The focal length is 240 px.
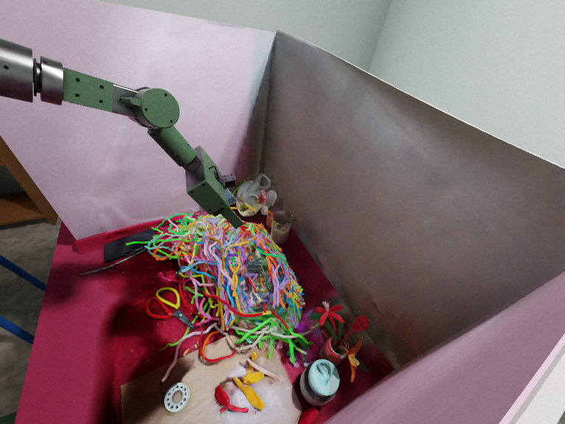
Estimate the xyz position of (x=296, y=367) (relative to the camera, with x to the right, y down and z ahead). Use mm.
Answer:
(36, 396, 615)

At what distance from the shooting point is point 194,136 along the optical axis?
74.8 centimetres

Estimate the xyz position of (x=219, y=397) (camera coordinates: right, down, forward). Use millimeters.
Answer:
(-141, 415, 543)

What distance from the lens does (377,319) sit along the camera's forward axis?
0.64 meters

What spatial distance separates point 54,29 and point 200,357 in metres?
0.76

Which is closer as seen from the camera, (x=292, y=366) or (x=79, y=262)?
(x=292, y=366)

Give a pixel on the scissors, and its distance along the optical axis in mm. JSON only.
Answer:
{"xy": [179, 314], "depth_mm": 662}

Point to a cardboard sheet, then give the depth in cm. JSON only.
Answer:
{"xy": [197, 411], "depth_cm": 52.9}

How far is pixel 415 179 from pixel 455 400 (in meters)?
0.37

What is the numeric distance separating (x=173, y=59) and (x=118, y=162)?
1.037 ft

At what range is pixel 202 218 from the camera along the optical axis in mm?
846

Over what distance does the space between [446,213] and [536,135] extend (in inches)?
59.56

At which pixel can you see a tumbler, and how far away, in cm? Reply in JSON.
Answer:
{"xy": [282, 230], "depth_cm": 83.6}

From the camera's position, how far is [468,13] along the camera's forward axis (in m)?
1.50

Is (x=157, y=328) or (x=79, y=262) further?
(x=79, y=262)

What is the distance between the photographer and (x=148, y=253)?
797 millimetres

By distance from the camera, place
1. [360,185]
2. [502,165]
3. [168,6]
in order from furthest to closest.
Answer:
[168,6], [360,185], [502,165]

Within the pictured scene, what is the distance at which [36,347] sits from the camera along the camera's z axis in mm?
578

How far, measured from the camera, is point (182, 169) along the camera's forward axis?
0.80 m

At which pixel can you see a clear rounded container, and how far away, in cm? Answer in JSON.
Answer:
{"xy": [248, 193], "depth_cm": 91.7}

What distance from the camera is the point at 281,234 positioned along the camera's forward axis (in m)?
0.85
